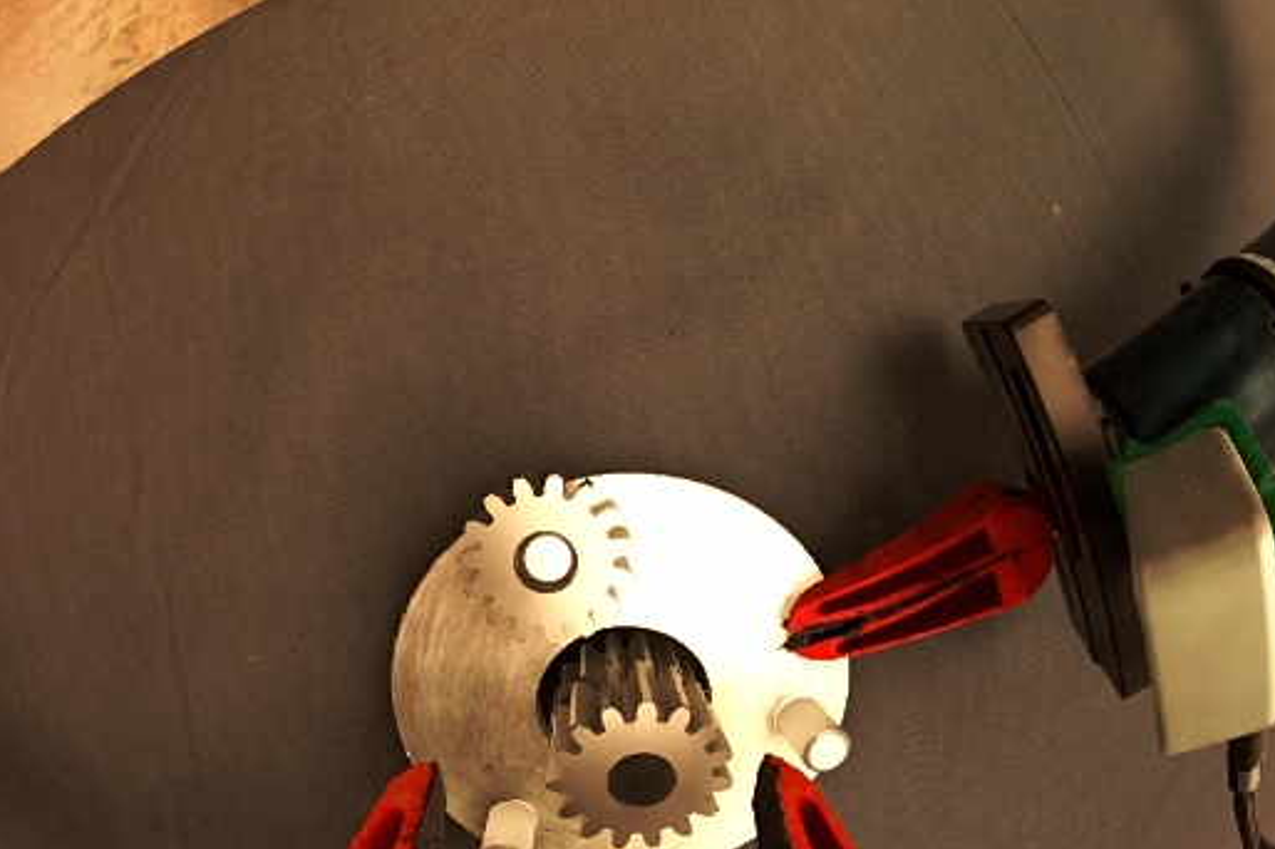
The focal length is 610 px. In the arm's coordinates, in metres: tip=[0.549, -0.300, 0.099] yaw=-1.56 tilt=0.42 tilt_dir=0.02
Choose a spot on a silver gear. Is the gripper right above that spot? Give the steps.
Silver gear: at (594, 539)
Going straight down, the gripper lands at: (598, 737)
Gap right in the picture ≈ -0.002 m
Gap up in the picture ≈ 0.043 m
Picture right, in the arm's axes = (cos(yaw), sin(yaw)) = (cos(-1.56), sin(-1.56)) = (0.011, -1.000)
Picture up, in the arm's axes = (-sin(yaw), cos(yaw)) = (1.000, 0.011)
Move = gap right × picture right + gap up × picture up = -0.002 × (0.011, -1.000) + 0.043 × (1.000, 0.011) = (0.043, 0.002) m
New position = tip + move = (0.549, -0.300) + (0.043, 0.002) = (0.592, -0.298) m
Distance to move = √(0.043² + 0.002²) = 0.043 m
Lined up (within 0.02 m)? 0.043 ≥ 0.02, so no
